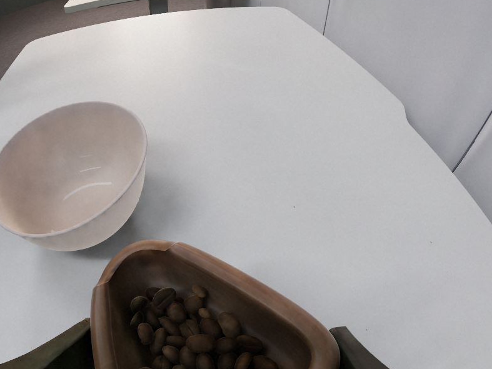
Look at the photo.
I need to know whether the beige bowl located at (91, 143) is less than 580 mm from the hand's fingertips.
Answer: Yes.
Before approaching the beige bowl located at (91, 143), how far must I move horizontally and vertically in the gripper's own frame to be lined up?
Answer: Left by 145 mm, up by 59 mm.
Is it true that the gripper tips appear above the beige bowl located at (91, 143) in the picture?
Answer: No.
